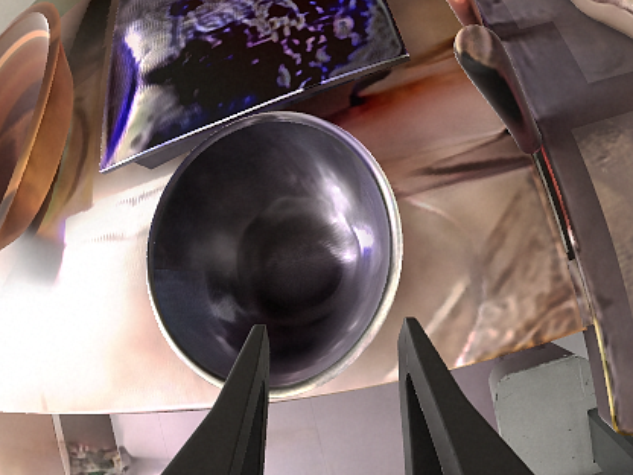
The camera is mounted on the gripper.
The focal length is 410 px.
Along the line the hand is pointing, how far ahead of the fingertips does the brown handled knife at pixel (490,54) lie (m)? Roughly 0.138m ahead of the tips.
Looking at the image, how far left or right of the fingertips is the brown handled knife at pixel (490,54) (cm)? 8.6cm right to line up with the brown handled knife at pixel (490,54).
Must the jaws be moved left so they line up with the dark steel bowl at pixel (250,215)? Yep.
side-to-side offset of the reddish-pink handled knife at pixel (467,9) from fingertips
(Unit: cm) It's 9.8cm right.
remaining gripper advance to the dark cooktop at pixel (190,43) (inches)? Roughly 12.1in.
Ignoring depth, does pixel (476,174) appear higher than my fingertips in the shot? Yep.
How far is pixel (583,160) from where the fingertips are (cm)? My estimate: 24.4cm.
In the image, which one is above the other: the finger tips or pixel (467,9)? Pixel (467,9) appears above the finger tips in the image.
